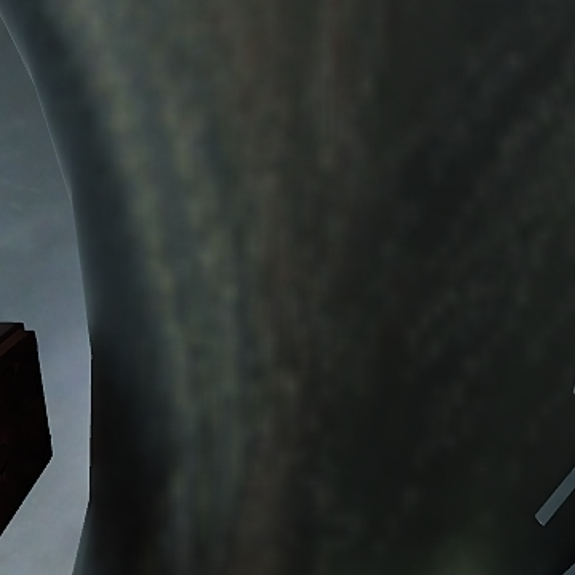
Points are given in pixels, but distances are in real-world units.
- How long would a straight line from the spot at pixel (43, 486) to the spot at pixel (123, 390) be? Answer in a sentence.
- The estimated distance from the spot at pixel (123, 390) to the spot at pixel (43, 486) is 0.317 m.
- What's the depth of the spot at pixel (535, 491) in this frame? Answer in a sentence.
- By my estimate, the spot at pixel (535, 491) is 0.041 m from the camera.
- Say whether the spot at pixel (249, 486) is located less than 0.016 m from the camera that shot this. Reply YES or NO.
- NO
